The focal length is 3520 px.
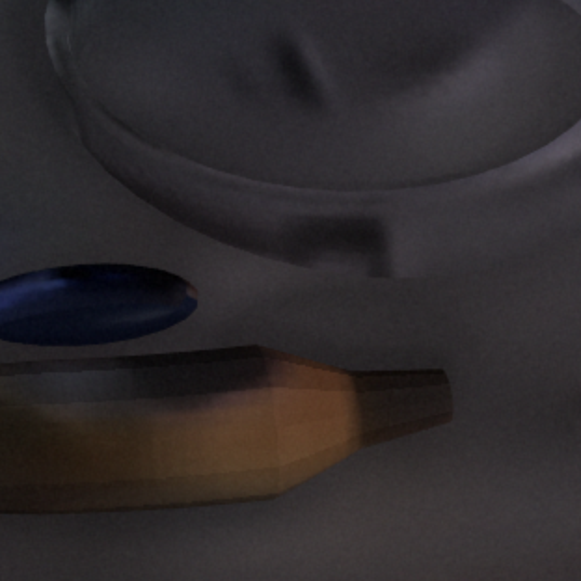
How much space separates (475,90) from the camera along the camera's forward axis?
0.51 meters

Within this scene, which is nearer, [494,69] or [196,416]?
[196,416]

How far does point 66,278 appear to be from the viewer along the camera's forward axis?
47.0 cm

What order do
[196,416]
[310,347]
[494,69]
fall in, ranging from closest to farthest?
[196,416]
[310,347]
[494,69]

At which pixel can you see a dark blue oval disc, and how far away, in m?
(90, 289), 0.468 m

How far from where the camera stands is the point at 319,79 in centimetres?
51.4

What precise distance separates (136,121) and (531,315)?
6.7cm

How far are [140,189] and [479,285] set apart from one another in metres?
0.05

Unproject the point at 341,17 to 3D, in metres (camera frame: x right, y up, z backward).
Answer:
(0.008, 0.041, -0.524)

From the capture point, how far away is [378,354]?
471 mm

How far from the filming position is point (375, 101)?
1.673ft

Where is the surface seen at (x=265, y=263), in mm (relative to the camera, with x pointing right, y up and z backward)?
(-3, 4, -483)

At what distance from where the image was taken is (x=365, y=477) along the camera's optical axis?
0.45m

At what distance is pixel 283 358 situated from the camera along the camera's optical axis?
1.463ft

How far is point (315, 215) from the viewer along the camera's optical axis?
484 mm

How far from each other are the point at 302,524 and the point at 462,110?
0.286 ft

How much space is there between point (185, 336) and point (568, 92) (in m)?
0.08

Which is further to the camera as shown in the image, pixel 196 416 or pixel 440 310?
pixel 440 310
